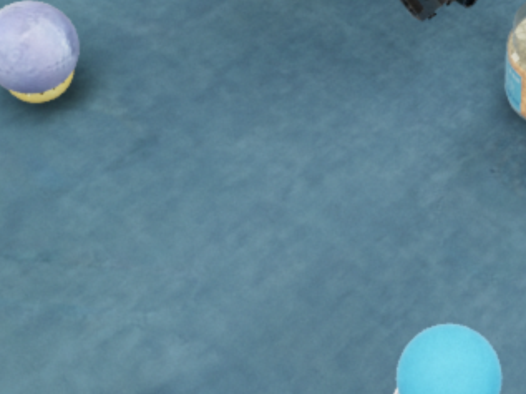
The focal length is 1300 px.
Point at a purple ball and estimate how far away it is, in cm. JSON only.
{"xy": [14, 44], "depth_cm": 83.9}
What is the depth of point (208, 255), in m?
0.799
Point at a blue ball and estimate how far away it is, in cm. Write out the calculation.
Pixel: (462, 383)
Edge pixels: (396, 378), (500, 378)
Size in the image = 500 - 396 = 104 px
True size ~ 4.9 cm
Depth = focal length * true size / size in the image = 1300 * 4.9 / 104 = 61.3 cm
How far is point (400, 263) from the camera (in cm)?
79.3
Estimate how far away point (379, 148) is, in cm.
85.6
